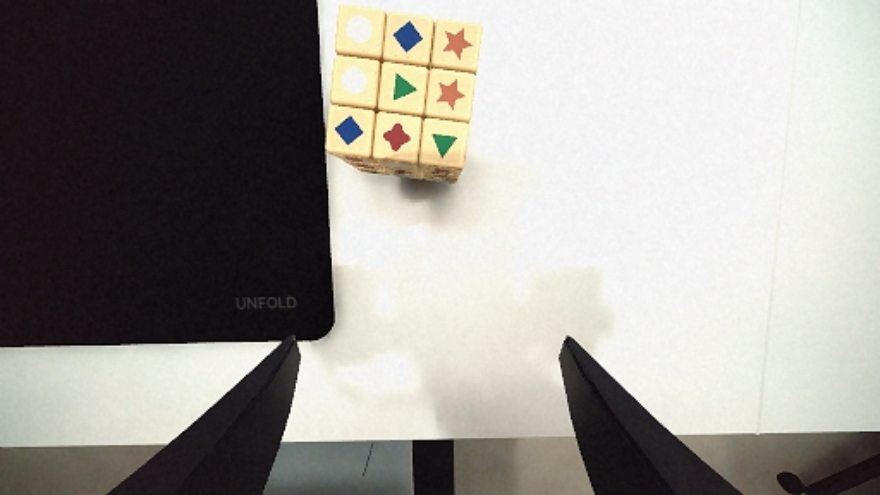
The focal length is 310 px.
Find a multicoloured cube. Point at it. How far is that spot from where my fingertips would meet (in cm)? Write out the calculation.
Where the fingertips would meet: at (432, 352), depth ≈ 10.4 cm
Multicoloured cube: at (415, 66), depth ≈ 12.3 cm
Ahead = object depth - fingertip depth = 12.3 - 10.4 = 1.9 cm
Right of the fingertips ≈ -0.7 cm
Down from the fingertips ≈ -10.7 cm
Straight-line distance = √(ahead² + right² + down²) = √(1.9² + (-0.7)² + (-10.7)²) = 10.9 cm
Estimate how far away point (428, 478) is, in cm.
88.8
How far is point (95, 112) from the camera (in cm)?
17.4
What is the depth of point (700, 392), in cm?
19.9
